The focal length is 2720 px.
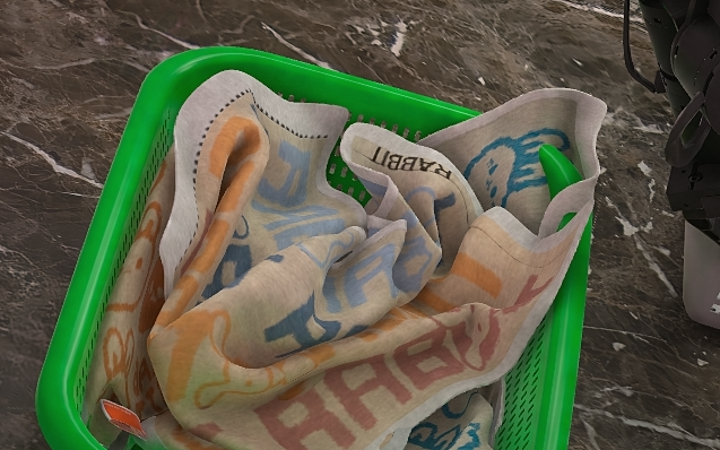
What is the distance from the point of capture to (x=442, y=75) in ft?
5.892

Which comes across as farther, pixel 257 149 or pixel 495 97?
pixel 495 97

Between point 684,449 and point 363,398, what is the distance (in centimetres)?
21.5

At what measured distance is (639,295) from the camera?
5.483 ft

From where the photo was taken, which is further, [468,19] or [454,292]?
[468,19]

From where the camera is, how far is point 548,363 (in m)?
1.449

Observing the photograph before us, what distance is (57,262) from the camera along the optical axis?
5.138ft

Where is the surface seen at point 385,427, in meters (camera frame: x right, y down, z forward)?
(0.014, 0.109, 1.463)

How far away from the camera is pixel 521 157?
1.585 meters

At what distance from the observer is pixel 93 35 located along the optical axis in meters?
1.737

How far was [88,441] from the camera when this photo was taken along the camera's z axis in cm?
132.3

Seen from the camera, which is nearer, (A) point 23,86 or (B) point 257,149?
(B) point 257,149

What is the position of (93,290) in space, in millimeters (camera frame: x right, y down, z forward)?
(-137, 33, 1404)

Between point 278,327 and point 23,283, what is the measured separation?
0.185 m

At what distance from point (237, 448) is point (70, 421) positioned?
127 millimetres

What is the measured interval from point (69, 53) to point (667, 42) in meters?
0.422

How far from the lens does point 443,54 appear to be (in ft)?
5.950

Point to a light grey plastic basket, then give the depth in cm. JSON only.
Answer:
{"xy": [702, 296], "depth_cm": 163.7}
